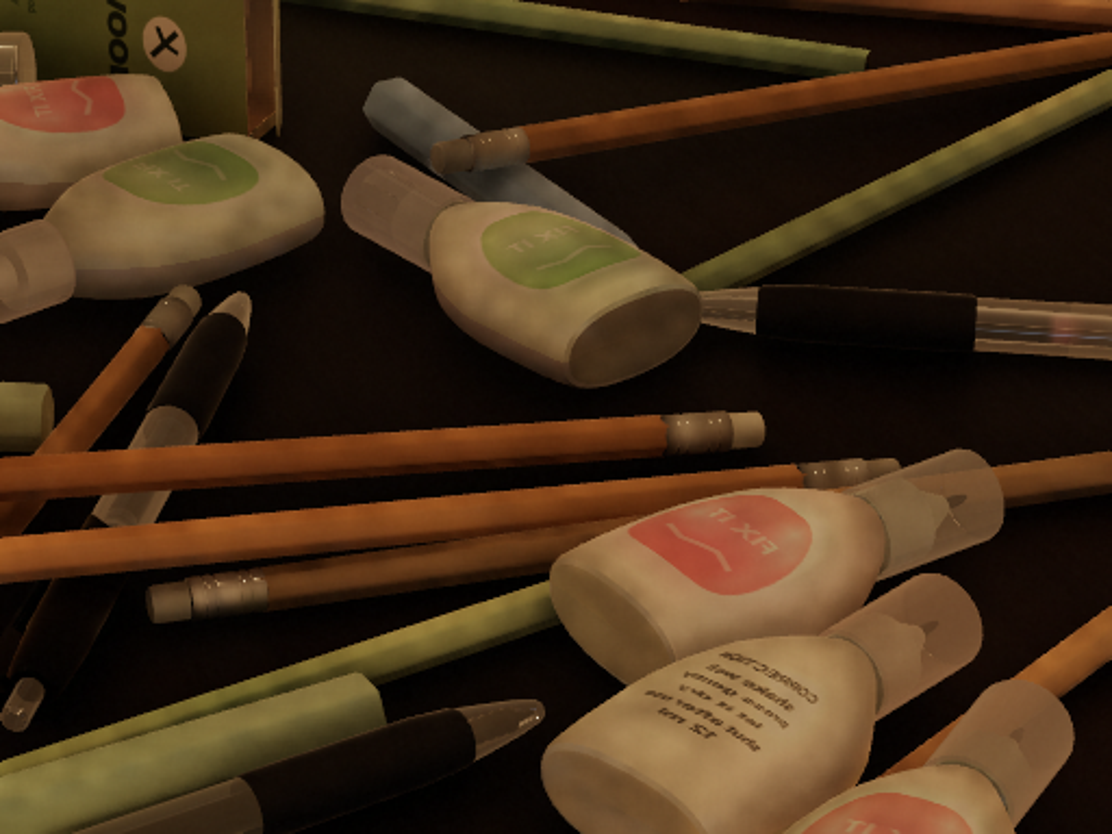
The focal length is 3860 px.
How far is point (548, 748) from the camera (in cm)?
58.1
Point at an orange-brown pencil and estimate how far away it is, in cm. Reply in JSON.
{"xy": [461, 565], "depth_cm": 64.6}
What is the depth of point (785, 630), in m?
0.62
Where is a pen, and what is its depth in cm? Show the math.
Location: (405, 767)
Endpoints: (303, 753), (326, 820)
Apparent span = √((326 - 303)² + (820 - 753)²) = 71 px
True span ≈ 1.1 cm
Distance from the camera = focal length × true span / apparent span = 3860 × 1.1 / 71 = 59.8 cm
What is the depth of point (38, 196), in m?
0.76
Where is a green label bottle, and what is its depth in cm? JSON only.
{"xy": [615, 326], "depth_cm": 70.5}
